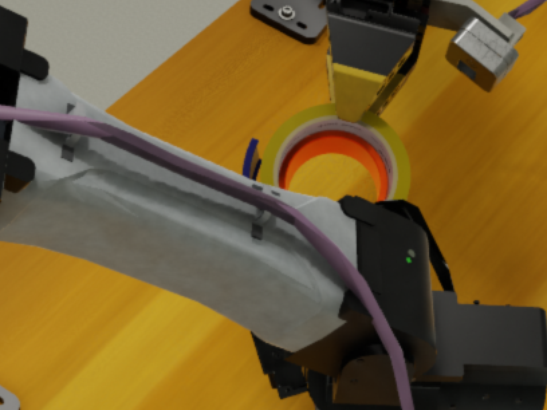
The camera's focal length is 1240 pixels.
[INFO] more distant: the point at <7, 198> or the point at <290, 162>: The point at <290, 162>
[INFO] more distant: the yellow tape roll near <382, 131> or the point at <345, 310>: The yellow tape roll near <382, 131>
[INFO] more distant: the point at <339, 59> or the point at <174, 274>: The point at <339, 59>
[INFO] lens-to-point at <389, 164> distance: 33 in
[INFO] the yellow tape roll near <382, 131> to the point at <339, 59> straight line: 2 in
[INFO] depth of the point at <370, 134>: 33 in
